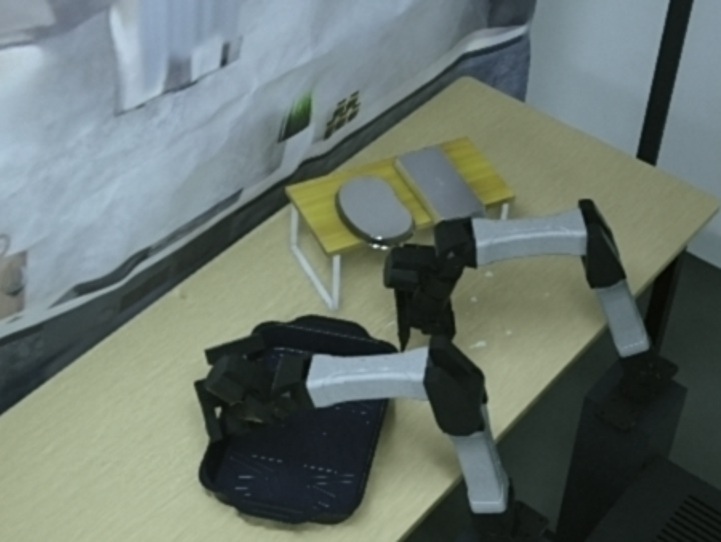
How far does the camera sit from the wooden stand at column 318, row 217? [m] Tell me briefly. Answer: Depth: 2.56 metres.
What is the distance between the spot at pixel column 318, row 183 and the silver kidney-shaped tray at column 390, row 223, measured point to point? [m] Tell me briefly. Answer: About 0.19 metres, straight-line.
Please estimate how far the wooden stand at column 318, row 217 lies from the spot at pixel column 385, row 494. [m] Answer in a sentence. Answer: I get 0.56 metres.
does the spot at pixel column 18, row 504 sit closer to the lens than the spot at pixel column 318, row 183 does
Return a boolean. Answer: true
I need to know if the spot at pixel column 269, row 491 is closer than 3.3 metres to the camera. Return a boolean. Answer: true
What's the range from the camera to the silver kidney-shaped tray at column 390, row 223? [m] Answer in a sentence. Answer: The silver kidney-shaped tray at column 390, row 223 sits about 2.52 metres away.
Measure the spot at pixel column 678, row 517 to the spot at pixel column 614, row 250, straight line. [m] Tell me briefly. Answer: Approximately 0.54 metres.
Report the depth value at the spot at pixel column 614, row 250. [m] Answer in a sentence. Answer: Its depth is about 2.18 metres.
